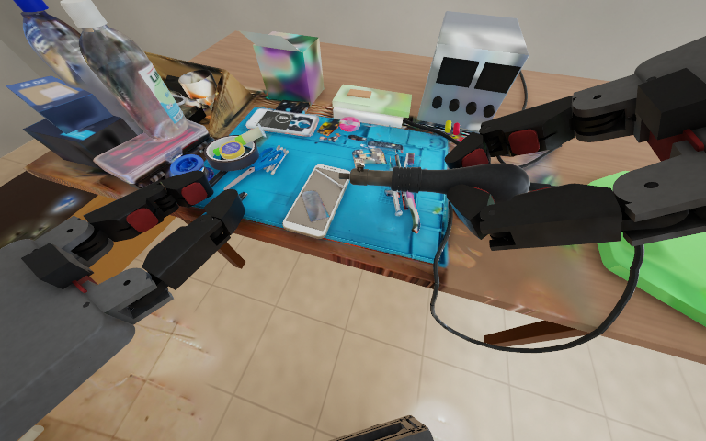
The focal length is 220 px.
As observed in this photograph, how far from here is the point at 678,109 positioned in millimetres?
148

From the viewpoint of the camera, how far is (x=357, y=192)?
40.0cm

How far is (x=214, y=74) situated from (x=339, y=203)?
442 mm

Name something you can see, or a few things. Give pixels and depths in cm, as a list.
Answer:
- white phone housing (290,127): 48.9 cm
- pale green box (370,99): 50.8 cm
- grey power supply (492,51): 39.2 cm
- clear tool case (143,148): 39.1 cm
- clear bottle (125,73): 31.9 cm
- blue silicone mat (275,194): 39.5 cm

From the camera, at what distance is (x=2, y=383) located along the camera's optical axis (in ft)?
0.571

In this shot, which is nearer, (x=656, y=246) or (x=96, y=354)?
(x=96, y=354)

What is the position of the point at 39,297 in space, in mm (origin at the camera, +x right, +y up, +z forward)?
(-303, -74, 215)

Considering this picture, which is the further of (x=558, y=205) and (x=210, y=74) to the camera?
(x=210, y=74)

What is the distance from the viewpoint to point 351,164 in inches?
17.29

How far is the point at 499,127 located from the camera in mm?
276

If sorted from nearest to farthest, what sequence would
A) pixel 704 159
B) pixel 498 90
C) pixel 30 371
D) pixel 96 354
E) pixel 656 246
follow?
pixel 704 159
pixel 30 371
pixel 96 354
pixel 656 246
pixel 498 90

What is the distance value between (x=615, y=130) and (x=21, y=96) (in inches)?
32.60

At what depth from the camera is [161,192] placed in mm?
317

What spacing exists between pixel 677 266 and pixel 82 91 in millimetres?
958

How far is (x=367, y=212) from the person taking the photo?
375mm

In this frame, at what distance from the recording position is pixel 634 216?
15.0 centimetres

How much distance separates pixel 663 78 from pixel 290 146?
474mm

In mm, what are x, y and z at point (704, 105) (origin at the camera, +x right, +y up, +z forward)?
(225, 74, 143)
